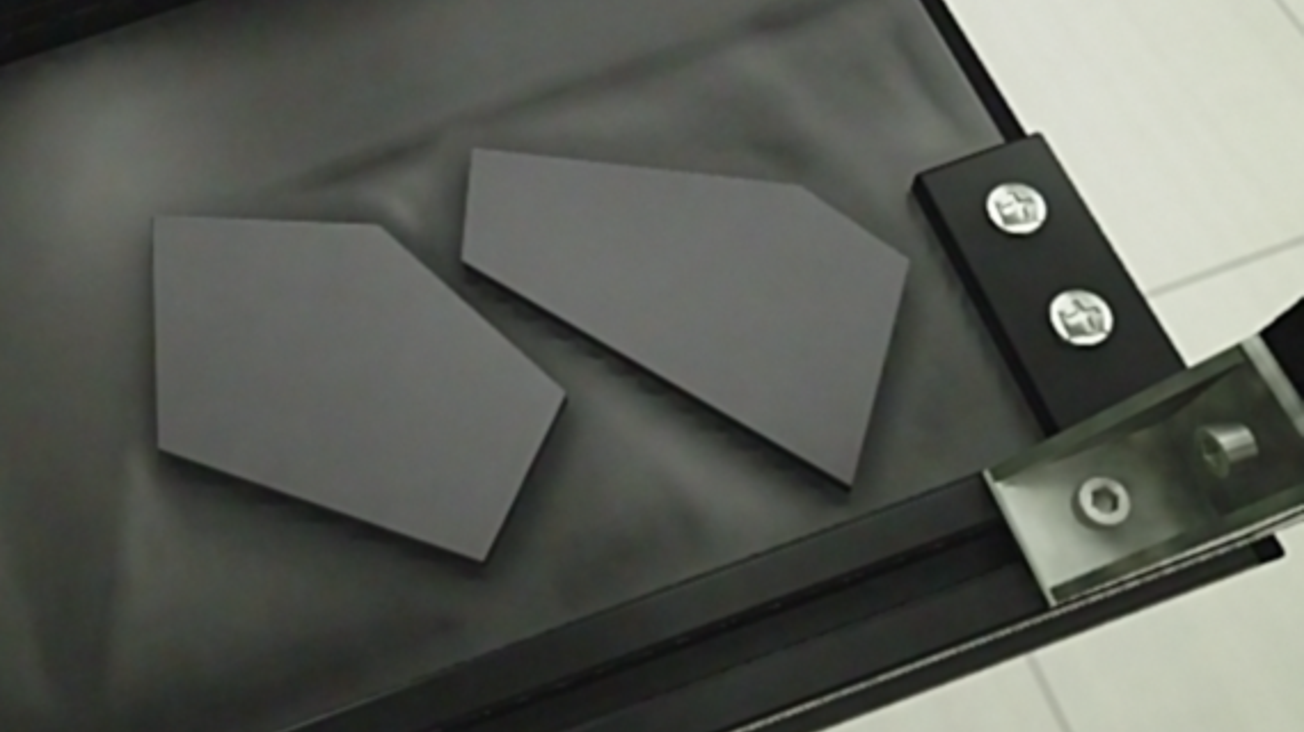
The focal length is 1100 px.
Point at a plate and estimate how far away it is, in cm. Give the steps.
Position in the image: (401, 424)
Opposite edges: (292, 500), (386, 231)
Span in the image = √((386 - 292)² + (500 - 231)²) = 285 px
Real span ≈ 4.9 cm
Distance from the camera = focal length · real span / span in the image = 1100 · 4.9 / 285 = 18.9 cm
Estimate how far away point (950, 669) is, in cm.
16.1
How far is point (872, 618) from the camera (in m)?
0.146
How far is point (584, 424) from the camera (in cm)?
18.3
